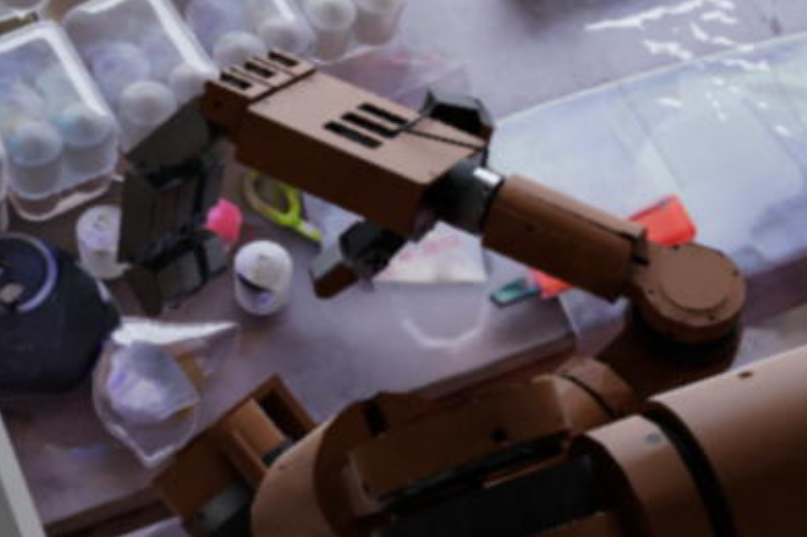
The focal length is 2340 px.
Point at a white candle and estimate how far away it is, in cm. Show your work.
Position in the image: (254, 278)
Edges: (263, 240), (263, 314)
Apparent size = 314 − 240 = 74 px
Real size ≈ 5.1 cm
Depth = focal length × real size ÷ apparent size = 2340 × 5.1 ÷ 74 = 161.3 cm
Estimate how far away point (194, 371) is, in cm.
154.2
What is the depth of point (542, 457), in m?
1.00
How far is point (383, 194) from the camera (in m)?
1.41
